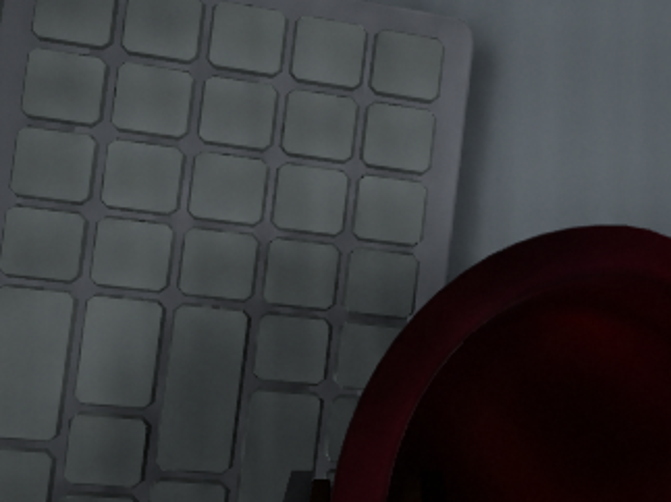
Give me the direct distance from pixel x=215, y=229 to pixel x=613, y=249. Measure in centimetres.
9.5

Where along the depth axis is pixel x=491, y=171, counting from the camera? Measure in centimetres.
21.7

How far does the camera sit from pixel x=613, y=249? Measure in centimetres.
13.6

Estimate how far from the lens pixel x=175, y=316 is. Measure in centimetres.
19.1

Can you tell how far pixel x=414, y=131 is from the camera? Measure in centimetres.
19.9

Now find how far pixel x=414, y=131 is from pixel x=491, y=171. Measure in centimetres.
3.0

how far away is pixel x=57, y=393 from the camera in this shot
Measure in centimetres.
18.8

